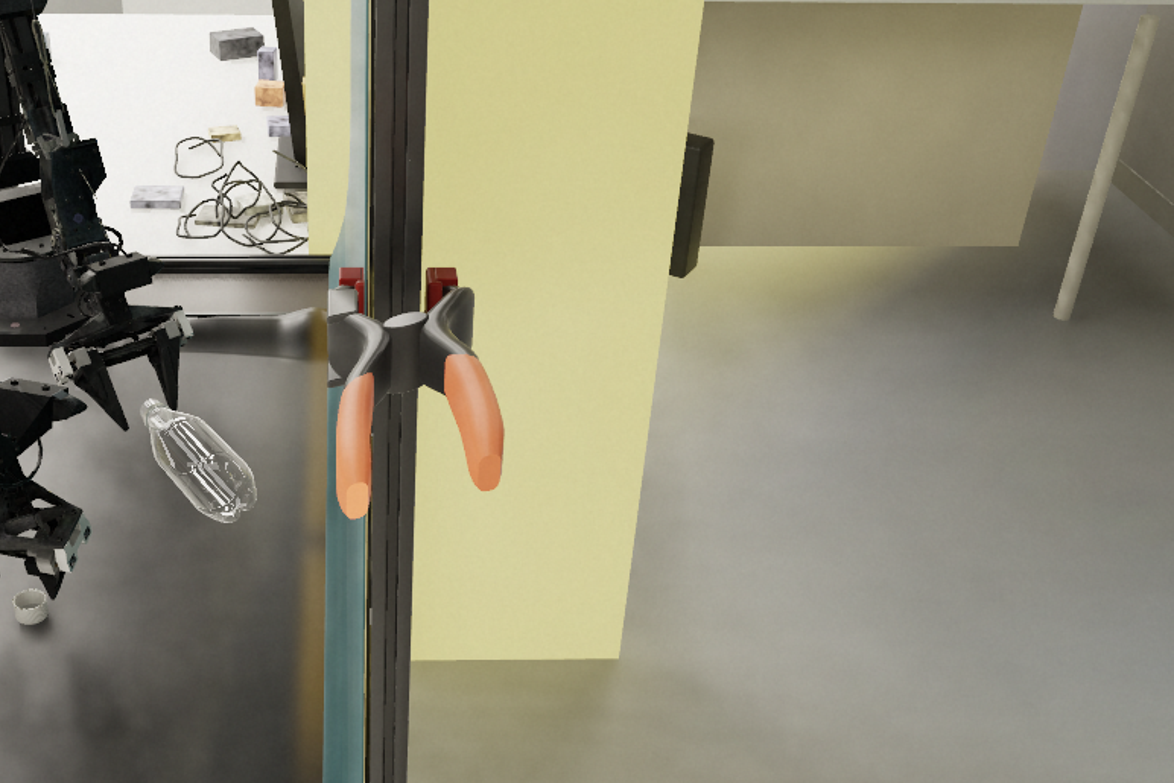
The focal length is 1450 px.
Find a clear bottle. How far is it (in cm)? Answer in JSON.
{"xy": [221, 488], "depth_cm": 141.6}
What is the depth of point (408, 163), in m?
0.581
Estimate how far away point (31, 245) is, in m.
1.737
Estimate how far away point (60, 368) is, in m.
1.536
